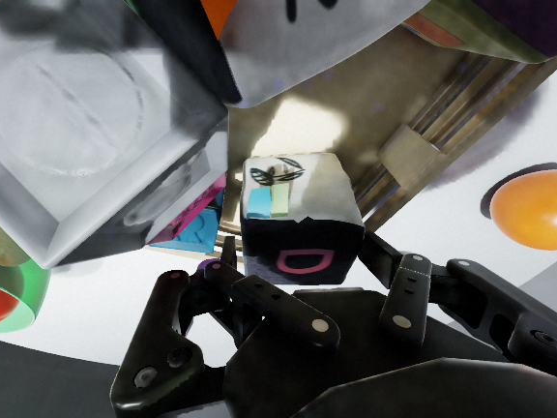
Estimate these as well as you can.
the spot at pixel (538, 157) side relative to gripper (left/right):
Right
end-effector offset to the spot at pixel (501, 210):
Right 20 cm, up 1 cm, forward 4 cm
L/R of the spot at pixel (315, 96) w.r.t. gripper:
Right
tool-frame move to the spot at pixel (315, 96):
Right 2 cm, up 10 cm, forward 2 cm
